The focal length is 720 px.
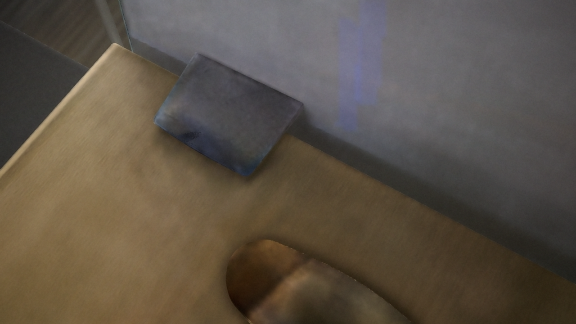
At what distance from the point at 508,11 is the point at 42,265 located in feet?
0.731

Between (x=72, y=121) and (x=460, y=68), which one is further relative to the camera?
(x=72, y=121)

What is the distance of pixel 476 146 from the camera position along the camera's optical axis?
0.992ft

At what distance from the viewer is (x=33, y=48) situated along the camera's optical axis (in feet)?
2.088

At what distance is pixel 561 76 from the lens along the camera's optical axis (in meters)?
0.247

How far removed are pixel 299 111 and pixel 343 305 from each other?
0.098m

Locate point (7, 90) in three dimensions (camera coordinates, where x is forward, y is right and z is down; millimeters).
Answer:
(616, -242, -62)

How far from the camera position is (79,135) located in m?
0.351

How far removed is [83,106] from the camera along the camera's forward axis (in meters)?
0.359

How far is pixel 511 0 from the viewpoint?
0.234 meters

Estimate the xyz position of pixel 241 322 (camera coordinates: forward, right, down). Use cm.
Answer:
(30.5, -2.0, 6.8)

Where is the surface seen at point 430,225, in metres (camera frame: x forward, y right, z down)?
(0.324, 0.065, 0.029)

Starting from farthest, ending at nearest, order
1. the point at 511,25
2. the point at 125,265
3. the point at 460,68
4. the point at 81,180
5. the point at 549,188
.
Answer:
the point at 81,180 → the point at 125,265 → the point at 549,188 → the point at 460,68 → the point at 511,25

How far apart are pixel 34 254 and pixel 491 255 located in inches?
8.04

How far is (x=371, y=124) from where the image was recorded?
33.0cm

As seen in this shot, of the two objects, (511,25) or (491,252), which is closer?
(511,25)

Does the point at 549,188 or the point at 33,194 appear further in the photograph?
the point at 33,194

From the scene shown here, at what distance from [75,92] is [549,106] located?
0.228 meters

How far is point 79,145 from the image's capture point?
348 mm

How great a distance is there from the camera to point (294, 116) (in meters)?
0.345

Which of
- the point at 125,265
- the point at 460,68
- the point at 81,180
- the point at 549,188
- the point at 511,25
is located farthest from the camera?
the point at 81,180

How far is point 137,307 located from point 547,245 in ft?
0.617

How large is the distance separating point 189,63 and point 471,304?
177mm
